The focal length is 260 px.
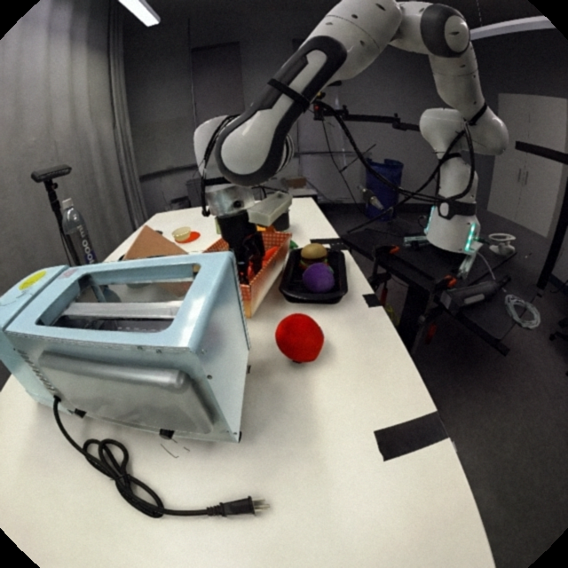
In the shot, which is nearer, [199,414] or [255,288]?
[199,414]

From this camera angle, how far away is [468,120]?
15.76 inches

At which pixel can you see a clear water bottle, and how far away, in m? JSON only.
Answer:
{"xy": [87, 253], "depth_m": 0.592}

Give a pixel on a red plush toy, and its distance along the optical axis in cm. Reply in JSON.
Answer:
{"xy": [298, 333], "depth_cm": 38.7}

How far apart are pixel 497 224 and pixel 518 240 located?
0.193 m

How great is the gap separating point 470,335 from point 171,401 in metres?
1.829

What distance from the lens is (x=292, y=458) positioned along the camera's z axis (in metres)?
0.283

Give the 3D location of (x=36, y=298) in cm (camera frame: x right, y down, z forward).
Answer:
(-36.9, 2.2, 25.9)

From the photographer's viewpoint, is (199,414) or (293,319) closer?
(199,414)

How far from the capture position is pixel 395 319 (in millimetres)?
1621

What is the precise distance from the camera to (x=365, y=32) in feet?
0.766

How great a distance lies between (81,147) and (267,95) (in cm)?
177.7

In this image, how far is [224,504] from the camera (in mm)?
215

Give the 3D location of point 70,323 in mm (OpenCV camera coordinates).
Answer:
(-318, 59, 289)

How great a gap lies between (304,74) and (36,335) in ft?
1.480

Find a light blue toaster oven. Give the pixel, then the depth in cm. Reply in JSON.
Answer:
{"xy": [158, 379], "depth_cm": 18.8}

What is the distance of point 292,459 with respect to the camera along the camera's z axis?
0.282 meters

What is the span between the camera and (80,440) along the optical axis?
271 mm

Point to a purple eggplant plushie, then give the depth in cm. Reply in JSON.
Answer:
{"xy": [319, 283], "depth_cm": 54.5}

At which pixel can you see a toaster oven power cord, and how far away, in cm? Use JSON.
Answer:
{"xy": [126, 493], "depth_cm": 20.5}

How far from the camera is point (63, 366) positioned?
188mm

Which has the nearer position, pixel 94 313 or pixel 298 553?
pixel 298 553
